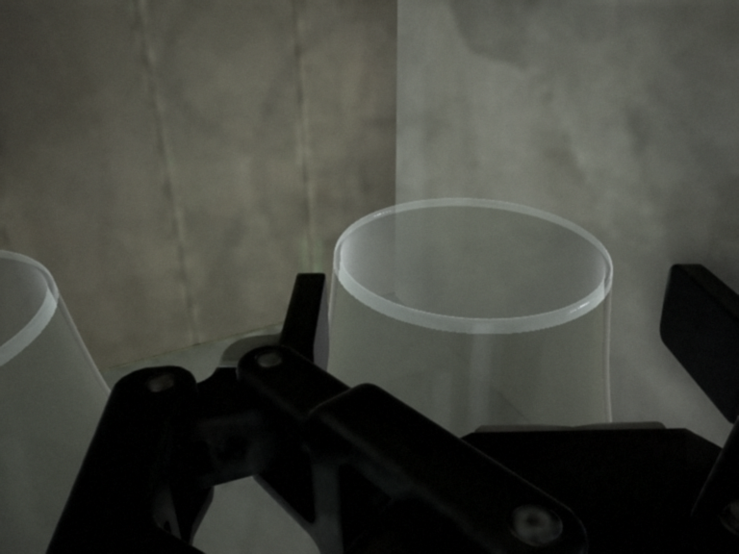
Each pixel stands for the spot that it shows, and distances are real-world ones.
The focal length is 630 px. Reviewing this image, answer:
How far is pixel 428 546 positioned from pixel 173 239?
23.0 centimetres

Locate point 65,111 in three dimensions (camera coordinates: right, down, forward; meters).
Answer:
(-0.116, -0.063, 0.240)

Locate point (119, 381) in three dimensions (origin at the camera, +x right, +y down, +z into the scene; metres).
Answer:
(-0.043, 0.018, 0.109)

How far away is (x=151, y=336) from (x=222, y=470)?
0.200 meters

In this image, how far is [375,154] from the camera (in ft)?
1.012

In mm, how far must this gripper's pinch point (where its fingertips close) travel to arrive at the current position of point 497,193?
82

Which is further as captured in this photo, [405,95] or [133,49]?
[405,95]

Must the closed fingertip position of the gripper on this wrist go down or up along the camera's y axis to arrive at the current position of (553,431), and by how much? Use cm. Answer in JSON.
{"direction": "down", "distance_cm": 2.3}

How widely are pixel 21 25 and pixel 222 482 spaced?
0.192 m

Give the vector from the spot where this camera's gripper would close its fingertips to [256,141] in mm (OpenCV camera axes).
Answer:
(-82, -61, 107)

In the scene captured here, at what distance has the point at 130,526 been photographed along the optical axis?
7.9 centimetres

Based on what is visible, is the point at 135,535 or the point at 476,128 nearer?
the point at 135,535

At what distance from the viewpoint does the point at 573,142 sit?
201 mm

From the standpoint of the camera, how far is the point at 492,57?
0.229 meters

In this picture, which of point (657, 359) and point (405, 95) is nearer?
point (657, 359)

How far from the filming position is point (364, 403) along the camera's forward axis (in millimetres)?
95

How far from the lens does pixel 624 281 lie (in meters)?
0.194

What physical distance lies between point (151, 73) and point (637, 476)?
0.229m

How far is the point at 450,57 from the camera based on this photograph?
25.2cm

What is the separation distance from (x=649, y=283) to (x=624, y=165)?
0.035 meters

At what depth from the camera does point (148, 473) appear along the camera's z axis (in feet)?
0.289

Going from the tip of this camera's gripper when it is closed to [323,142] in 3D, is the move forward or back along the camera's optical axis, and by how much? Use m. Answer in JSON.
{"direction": "forward", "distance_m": 0.121}

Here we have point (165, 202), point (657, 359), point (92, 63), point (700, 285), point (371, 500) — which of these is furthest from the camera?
point (165, 202)

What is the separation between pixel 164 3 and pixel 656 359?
21.5 cm

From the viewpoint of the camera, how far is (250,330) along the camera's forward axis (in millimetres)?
321

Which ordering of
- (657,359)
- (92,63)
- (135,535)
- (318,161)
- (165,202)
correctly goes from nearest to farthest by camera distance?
1. (135,535)
2. (657,359)
3. (92,63)
4. (165,202)
5. (318,161)

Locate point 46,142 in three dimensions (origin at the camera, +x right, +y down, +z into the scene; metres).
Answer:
(-0.124, -0.052, 0.242)
